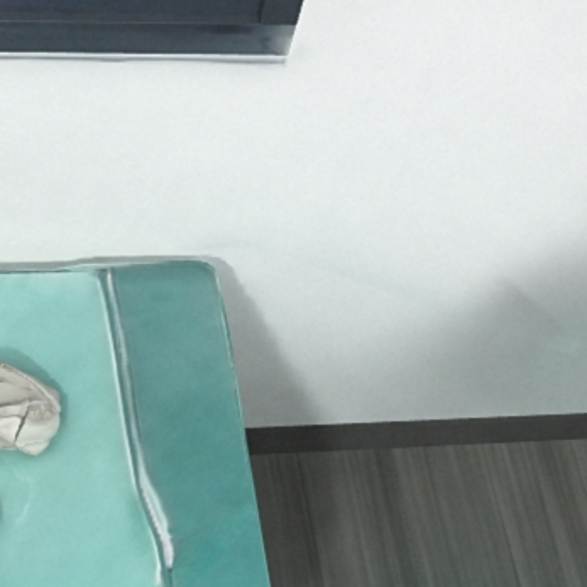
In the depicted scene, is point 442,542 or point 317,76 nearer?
point 317,76

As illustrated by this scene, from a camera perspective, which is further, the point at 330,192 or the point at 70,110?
the point at 330,192

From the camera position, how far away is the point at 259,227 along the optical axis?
2.26 metres

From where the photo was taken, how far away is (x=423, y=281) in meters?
2.46

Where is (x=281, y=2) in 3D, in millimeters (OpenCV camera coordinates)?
(-16, -361, 1880)

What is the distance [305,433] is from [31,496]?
3.077 ft

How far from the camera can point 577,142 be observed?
222.5 centimetres

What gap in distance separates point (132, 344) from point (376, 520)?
34.07 inches

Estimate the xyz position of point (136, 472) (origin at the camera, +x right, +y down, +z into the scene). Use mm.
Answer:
(-214, 243, 1993)

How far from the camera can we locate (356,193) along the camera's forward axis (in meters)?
2.23

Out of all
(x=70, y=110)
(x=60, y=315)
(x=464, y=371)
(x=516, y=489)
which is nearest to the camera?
(x=70, y=110)

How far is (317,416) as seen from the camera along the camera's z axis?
2.77 metres

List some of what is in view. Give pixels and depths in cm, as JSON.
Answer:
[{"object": "crumpled white cloth", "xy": [21, 425], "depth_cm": 193.7}]

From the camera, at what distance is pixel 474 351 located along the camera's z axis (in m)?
2.67

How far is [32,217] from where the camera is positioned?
2.15 metres

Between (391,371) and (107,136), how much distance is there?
856 mm

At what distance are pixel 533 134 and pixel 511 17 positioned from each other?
253mm

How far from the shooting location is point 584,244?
244.9 cm
